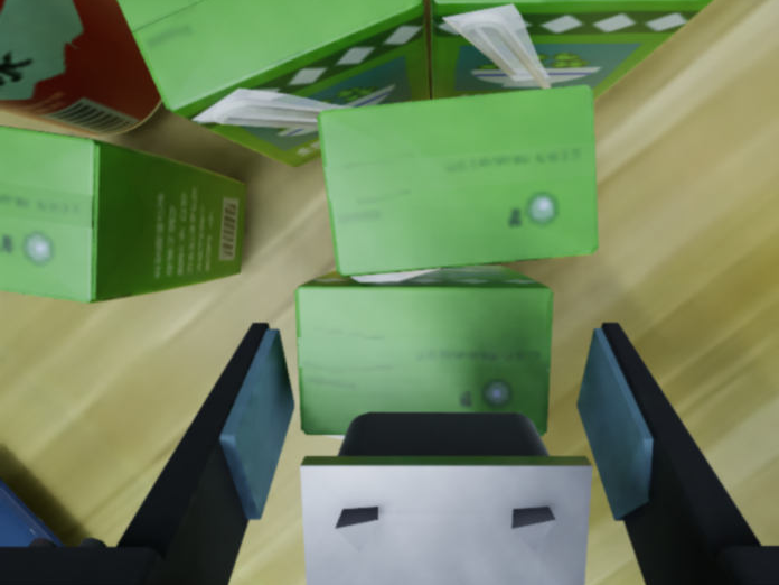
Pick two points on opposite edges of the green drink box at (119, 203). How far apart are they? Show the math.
Physical span ≈ 4.0 cm
Endpoints: (106, 301), (127, 148)
Span in pixels = √((127 - 106)² + (301 - 148)²) = 154 px
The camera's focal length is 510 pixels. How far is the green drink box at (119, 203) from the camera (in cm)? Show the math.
Depth = focal length · physical span / span in pixels = 510 · 4.0 / 154 = 13.2 cm
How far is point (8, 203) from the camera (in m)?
0.121
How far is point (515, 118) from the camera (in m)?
0.117
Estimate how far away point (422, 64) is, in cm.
14.8
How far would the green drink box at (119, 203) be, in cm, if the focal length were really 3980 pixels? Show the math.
Depth = focal length · physical span / span in pixels = 3980 · 4.0 / 154 = 103.4 cm
